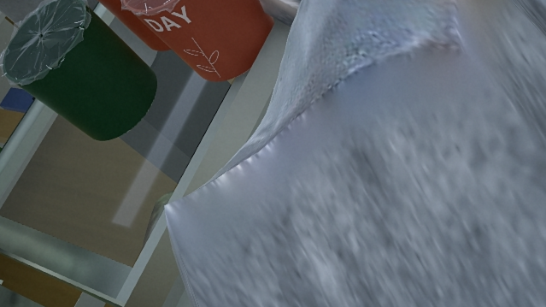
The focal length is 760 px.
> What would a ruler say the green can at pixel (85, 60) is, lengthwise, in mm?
115
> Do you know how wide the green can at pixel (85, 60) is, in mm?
73
